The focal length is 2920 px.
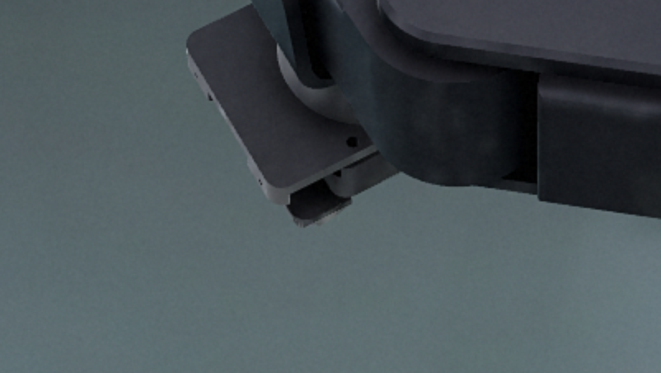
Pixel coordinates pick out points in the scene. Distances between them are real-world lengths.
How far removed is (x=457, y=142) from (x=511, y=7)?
0.163 feet

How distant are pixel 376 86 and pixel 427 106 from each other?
1.9 cm

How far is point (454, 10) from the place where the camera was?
32.10 inches

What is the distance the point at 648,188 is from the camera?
2.763 feet

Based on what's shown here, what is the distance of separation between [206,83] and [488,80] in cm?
15.7

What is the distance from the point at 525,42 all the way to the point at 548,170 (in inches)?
2.04

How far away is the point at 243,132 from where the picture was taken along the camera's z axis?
942 millimetres

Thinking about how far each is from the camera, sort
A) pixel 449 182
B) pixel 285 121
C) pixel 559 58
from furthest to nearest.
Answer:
pixel 285 121, pixel 449 182, pixel 559 58

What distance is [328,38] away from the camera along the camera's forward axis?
2.841 feet

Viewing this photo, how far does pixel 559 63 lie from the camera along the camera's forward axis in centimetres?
80.8

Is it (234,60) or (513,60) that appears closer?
(513,60)

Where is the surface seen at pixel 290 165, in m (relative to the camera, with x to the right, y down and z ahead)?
(-0.013, -0.007, 0.937)

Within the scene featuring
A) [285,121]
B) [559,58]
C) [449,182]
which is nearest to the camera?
[559,58]

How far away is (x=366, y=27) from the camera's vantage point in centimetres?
82.8

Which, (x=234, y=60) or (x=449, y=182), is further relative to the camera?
(x=234, y=60)

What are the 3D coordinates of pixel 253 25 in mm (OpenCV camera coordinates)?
(-25, -53, 959)

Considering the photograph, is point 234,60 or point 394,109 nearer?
point 394,109

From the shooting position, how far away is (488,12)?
0.814 metres

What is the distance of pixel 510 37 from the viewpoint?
81.0 centimetres

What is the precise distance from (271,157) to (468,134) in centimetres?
11.4

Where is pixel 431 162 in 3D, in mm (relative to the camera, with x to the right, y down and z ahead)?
(30, -7, 856)

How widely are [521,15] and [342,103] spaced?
0.130 m

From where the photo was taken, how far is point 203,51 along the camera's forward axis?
0.955 m
